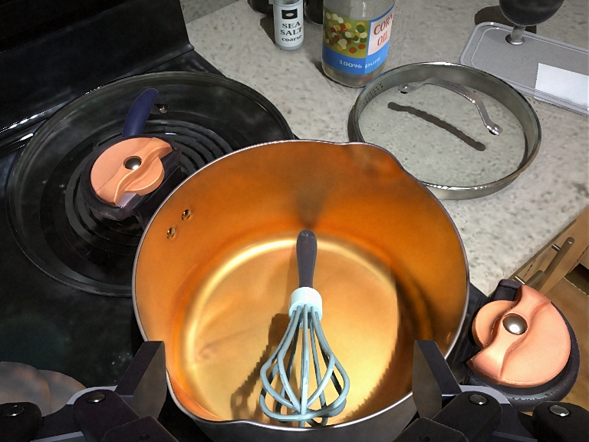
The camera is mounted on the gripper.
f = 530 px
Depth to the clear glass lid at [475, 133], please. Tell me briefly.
Roughly 617 millimetres from the viewpoint.
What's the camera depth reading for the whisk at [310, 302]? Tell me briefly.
About 376 millimetres from the camera.
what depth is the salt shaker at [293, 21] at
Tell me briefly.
Roughly 754 millimetres from the viewpoint.
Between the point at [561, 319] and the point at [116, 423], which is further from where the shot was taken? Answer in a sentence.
It's the point at [561, 319].
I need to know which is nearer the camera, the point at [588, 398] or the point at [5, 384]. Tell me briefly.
Closer: the point at [5, 384]
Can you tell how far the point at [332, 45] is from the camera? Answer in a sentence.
I'd say 700 millimetres.
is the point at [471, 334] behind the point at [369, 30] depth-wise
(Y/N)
N
